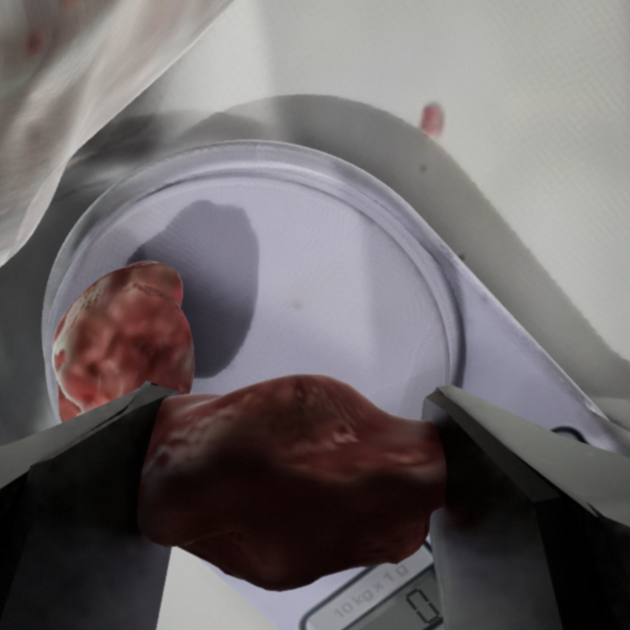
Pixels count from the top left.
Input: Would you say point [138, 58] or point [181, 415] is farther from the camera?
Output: The farther one is point [138, 58].
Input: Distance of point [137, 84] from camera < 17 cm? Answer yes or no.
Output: no
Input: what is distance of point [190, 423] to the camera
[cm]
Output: 9.3 cm.
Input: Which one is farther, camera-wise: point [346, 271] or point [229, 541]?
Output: I think point [346, 271].
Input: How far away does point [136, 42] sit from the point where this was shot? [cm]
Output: Close to 22.6 cm.
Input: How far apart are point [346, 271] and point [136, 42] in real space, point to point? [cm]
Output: That's roughly 9.9 cm.
